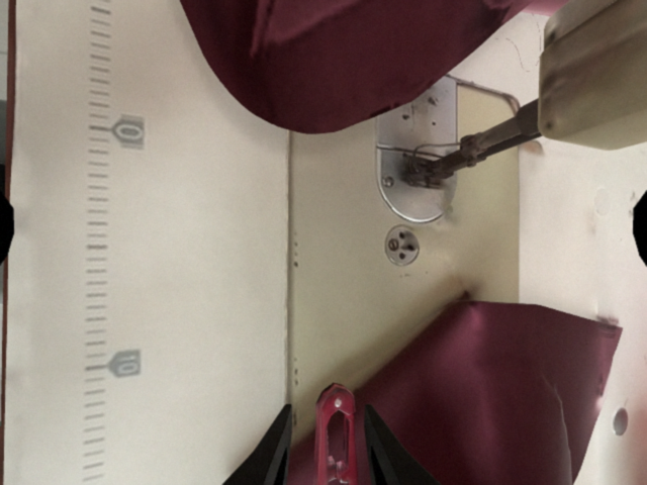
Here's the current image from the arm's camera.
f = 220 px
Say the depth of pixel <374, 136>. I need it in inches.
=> About 5.2 inches
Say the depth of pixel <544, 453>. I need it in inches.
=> About 5.4 inches
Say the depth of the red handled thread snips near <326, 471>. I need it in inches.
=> About 4.1 inches
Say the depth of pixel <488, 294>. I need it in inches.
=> About 6.3 inches
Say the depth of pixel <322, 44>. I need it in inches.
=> About 3.5 inches
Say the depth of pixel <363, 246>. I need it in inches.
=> About 5.1 inches
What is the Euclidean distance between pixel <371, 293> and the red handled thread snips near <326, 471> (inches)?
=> About 3.4 inches
